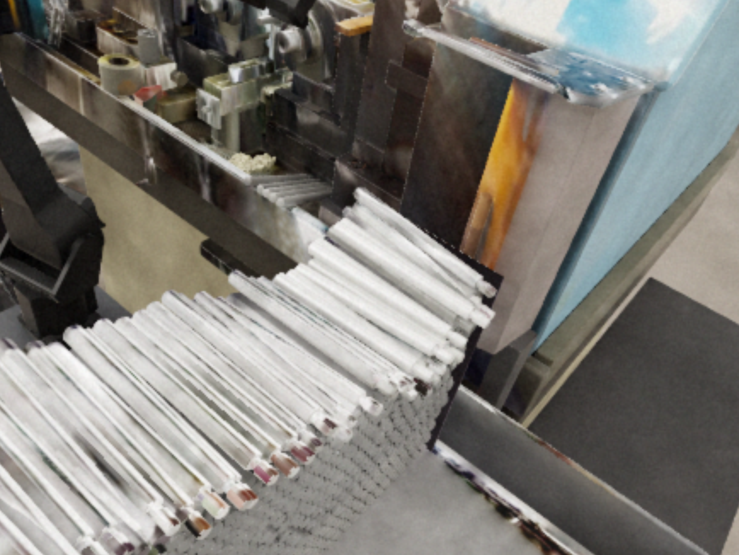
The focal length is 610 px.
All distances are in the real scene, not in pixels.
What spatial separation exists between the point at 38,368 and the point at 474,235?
37.0cm

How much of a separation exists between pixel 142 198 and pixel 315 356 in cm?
94.1

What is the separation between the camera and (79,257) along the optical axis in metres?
0.62

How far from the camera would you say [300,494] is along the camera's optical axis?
440 mm

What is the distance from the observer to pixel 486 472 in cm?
68.7

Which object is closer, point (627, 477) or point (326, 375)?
point (326, 375)

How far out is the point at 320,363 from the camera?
451mm

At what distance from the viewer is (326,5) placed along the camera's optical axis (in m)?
0.90

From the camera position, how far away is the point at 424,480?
0.66 m

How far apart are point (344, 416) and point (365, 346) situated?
0.08m

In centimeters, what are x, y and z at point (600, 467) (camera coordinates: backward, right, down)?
(-81.5, 31.9, 26.3)

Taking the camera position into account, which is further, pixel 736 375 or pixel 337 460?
pixel 736 375

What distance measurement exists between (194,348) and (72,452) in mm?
111

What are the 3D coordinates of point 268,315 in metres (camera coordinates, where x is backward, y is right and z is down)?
(-0.504, -0.083, 0.032)

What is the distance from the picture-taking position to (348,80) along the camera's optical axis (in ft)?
2.94

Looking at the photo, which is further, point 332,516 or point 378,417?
point 332,516

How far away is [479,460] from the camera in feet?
2.24
